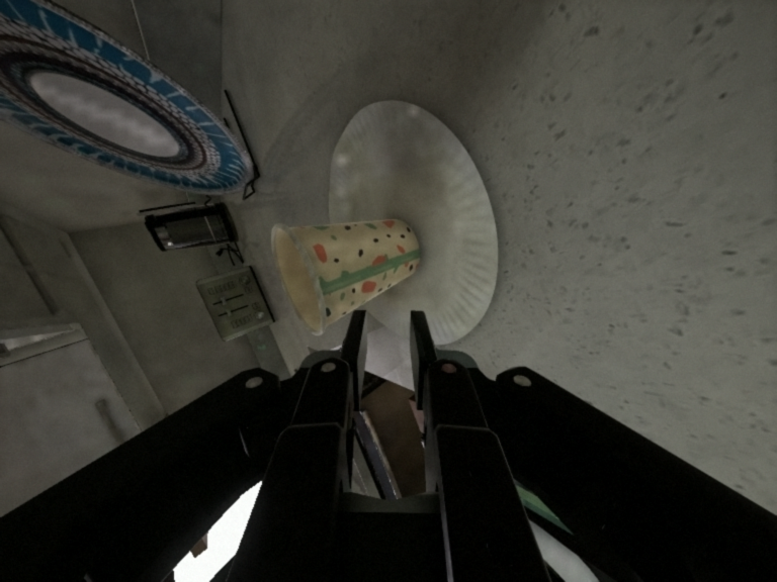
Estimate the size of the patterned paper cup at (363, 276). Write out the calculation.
Physical span ≈ 12.1 cm
Edge pixels: (280, 280), (409, 275)
Span in the image = sqrt((409 - 280)^2 + (280 - 275)^2) = 129 px
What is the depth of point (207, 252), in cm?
115.7
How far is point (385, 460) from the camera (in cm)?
86.4
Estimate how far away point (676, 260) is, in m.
0.111
